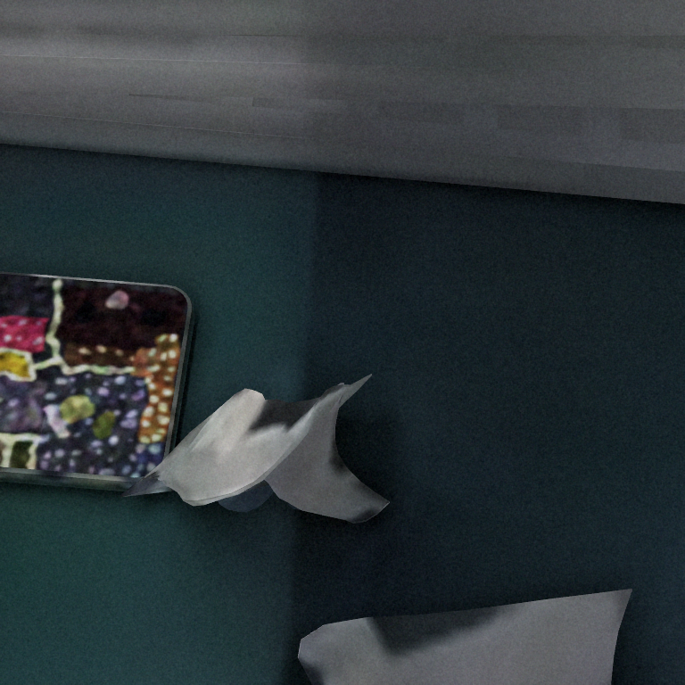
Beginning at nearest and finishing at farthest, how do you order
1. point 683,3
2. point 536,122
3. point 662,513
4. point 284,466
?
point 284,466 < point 662,513 < point 683,3 < point 536,122

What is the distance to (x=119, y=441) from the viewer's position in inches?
15.81

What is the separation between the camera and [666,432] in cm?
42.4

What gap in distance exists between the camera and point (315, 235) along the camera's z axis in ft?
1.516

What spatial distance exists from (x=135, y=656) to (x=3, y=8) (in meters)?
0.245

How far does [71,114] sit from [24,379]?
11.5 centimetres

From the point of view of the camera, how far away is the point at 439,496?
1.337 feet

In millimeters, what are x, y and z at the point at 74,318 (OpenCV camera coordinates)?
(-98, -9, 426)

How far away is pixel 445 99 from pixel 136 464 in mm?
193

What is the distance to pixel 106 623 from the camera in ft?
1.246

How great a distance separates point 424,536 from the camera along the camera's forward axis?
1.312 ft

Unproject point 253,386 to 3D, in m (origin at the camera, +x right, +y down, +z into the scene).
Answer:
(-0.032, 0.016, 0.427)

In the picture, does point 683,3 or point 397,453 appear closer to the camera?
point 397,453

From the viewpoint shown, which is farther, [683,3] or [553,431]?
[683,3]

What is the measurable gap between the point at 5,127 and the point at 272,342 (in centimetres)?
14.3

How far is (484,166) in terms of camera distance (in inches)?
18.36

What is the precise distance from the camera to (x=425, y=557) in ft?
1.300
